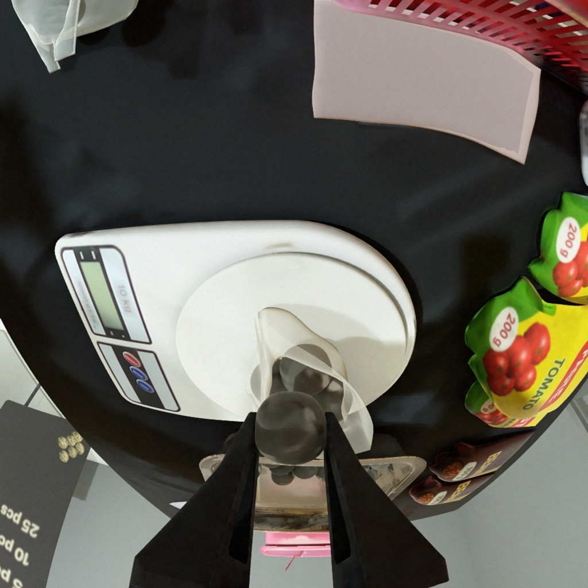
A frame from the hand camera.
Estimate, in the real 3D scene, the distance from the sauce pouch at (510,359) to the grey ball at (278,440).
It comes to 158 mm.
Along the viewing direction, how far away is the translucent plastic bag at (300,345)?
132 mm from the camera.
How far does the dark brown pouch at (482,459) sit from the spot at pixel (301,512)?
I'd say 310 mm.
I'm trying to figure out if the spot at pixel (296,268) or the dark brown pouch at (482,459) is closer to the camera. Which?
The spot at pixel (296,268) is nearer the lens.
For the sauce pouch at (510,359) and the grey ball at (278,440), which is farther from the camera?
The sauce pouch is farther.
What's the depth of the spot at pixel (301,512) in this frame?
407 mm from the camera.
